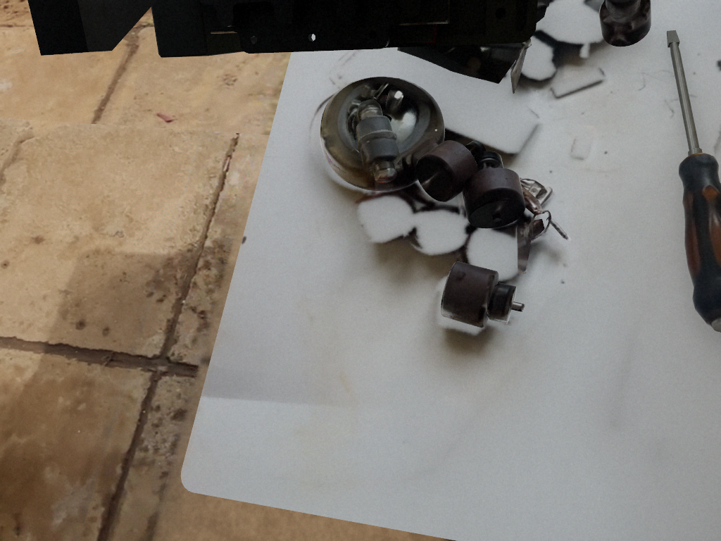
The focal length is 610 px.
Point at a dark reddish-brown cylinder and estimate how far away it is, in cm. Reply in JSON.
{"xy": [447, 172], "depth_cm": 39.3}
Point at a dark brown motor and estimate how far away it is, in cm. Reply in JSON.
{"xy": [467, 289], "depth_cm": 36.4}
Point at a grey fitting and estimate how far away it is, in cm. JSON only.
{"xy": [372, 130], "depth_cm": 40.6}
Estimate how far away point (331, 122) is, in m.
0.438
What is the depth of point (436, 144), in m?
0.428
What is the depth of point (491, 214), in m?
0.396
